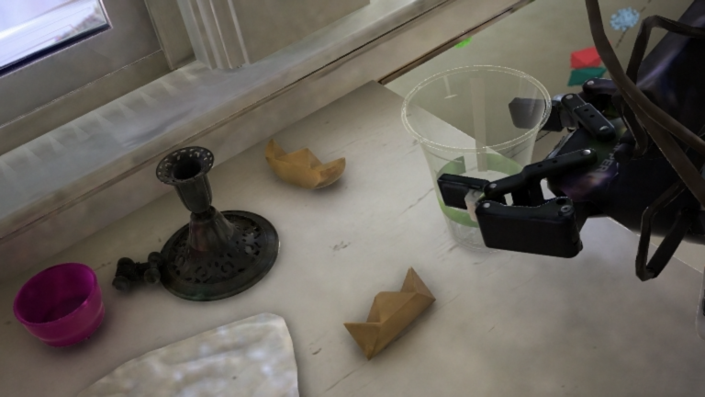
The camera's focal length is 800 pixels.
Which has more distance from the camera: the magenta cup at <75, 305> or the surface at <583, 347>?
magenta cup at <75, 305>
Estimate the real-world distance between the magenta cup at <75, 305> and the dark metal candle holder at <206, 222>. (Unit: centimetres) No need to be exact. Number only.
12
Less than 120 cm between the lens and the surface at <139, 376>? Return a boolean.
true
